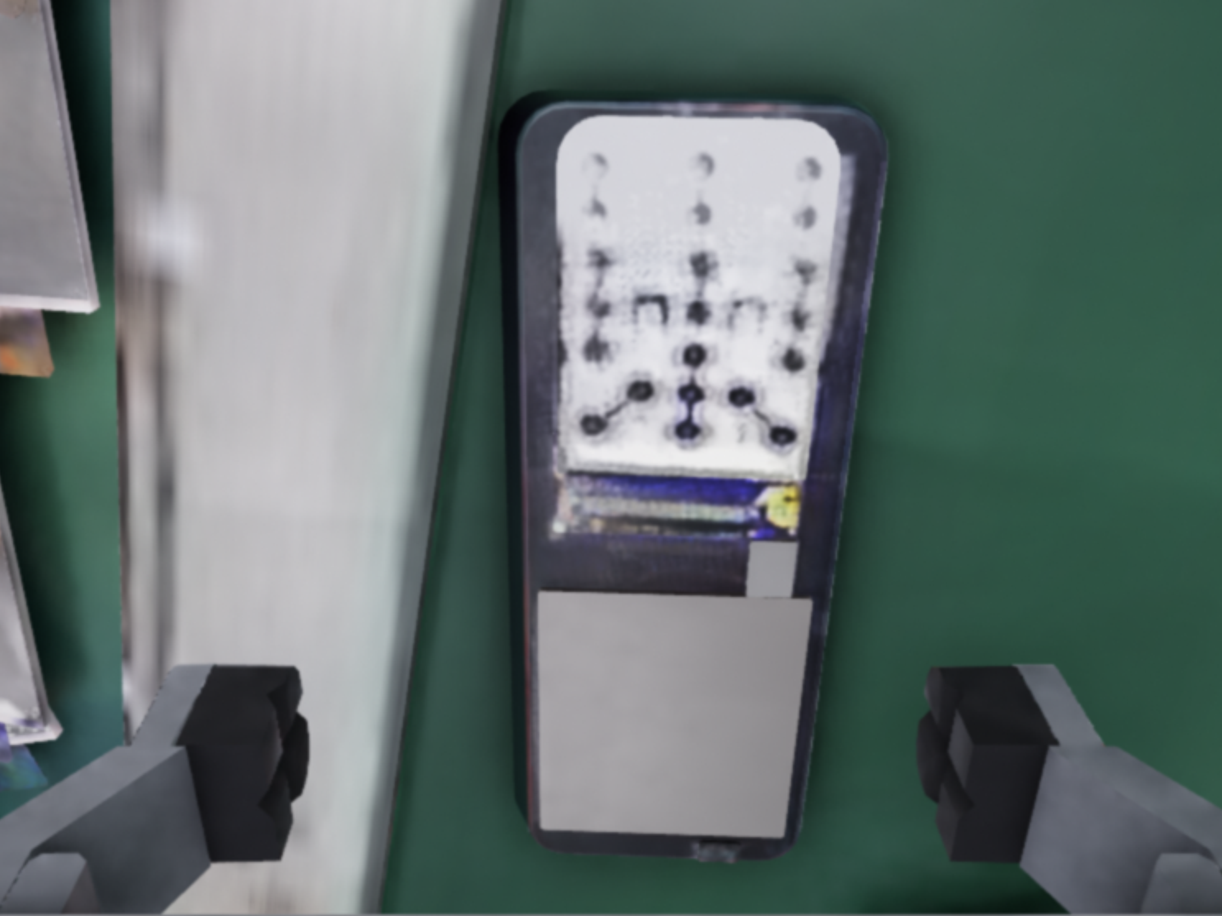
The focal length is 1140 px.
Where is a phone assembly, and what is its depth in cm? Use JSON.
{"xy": [706, 439], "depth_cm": 16.4}
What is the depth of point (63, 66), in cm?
14.8
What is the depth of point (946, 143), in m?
0.154
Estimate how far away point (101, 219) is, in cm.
15.7
